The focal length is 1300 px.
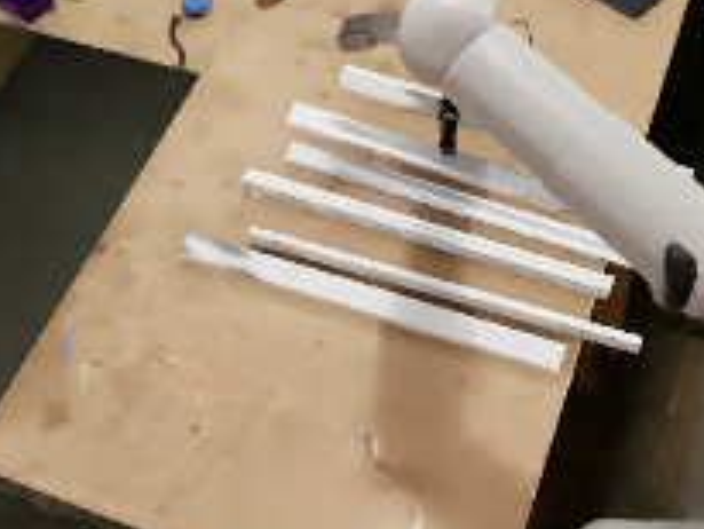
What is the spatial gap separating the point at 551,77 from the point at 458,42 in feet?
0.281

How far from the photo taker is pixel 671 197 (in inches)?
43.34

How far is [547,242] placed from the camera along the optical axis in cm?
168.0

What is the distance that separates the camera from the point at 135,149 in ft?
5.863

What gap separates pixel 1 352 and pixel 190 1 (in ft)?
2.106

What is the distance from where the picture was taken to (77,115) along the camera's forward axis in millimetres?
1829

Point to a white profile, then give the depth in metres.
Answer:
(458, 207), 1.704 metres

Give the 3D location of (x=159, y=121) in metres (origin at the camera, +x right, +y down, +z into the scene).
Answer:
(-0.275, -0.203, 1.817)

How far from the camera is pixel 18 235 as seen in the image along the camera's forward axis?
1.700 m

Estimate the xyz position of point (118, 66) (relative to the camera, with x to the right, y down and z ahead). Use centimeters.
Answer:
(-34.8, -29.3, 188.6)

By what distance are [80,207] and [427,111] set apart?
1.631ft

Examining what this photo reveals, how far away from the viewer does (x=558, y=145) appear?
1120mm

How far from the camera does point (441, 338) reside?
1.596m

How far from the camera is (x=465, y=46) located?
114.6 cm
